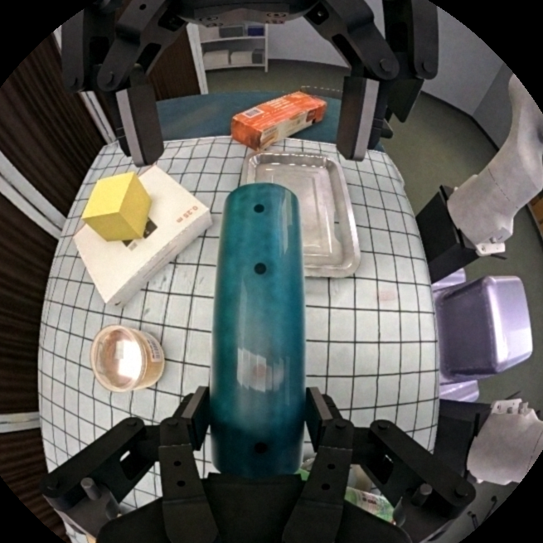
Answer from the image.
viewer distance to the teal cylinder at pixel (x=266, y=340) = 9.8 cm
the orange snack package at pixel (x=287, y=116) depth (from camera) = 38.6 cm
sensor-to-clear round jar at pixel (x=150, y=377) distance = 22.3 cm
